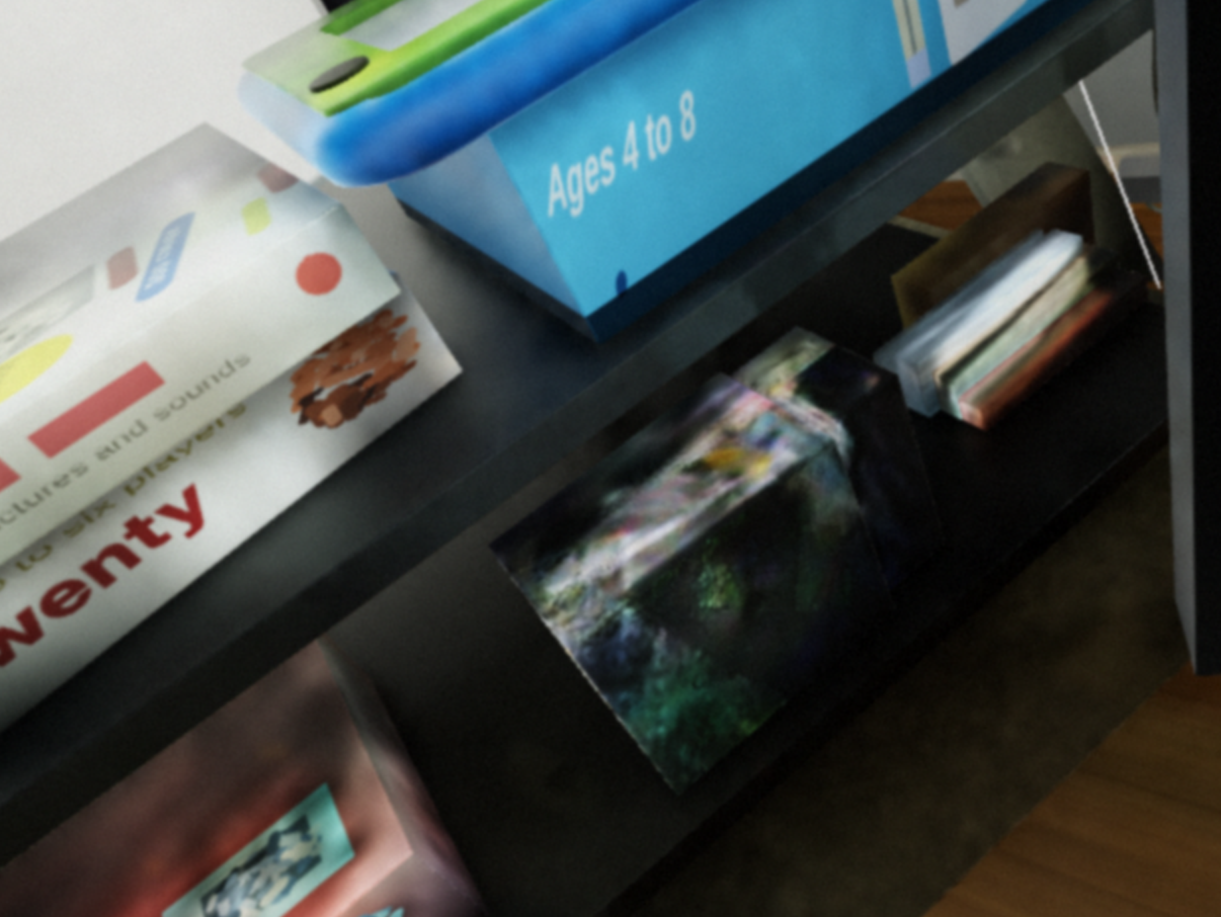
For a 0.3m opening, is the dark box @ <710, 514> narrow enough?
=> Yes
